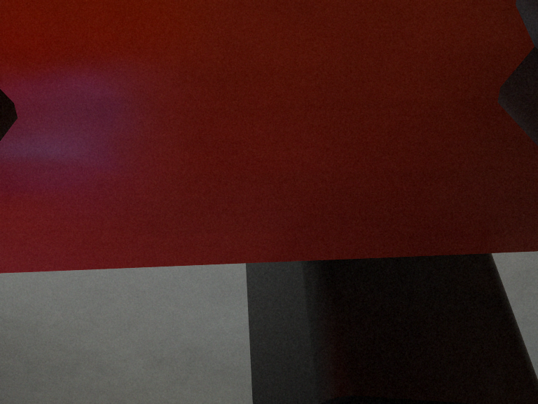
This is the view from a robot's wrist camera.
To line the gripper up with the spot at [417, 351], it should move 102 millimeters to the right and 251 millimeters down.
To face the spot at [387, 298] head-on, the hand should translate 88 millimeters to the right and 236 millimeters down.
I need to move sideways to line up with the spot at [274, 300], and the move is 16 millimeters to the right.
